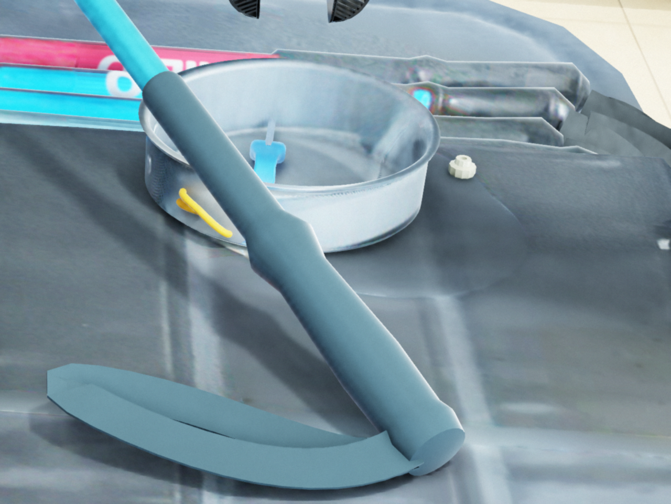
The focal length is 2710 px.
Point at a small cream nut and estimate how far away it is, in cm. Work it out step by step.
Pixel: (462, 165)
Edge pixels: (448, 164), (475, 168)
Apparent size = √((475 − 448)² + (168 − 164)²) = 27 px
True size ≈ 1.5 cm
Depth = focal length × true size / apparent size = 2710 × 1.5 / 27 = 150.6 cm
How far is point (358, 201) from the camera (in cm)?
135.5
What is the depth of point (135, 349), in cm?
126.3
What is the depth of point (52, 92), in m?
1.668
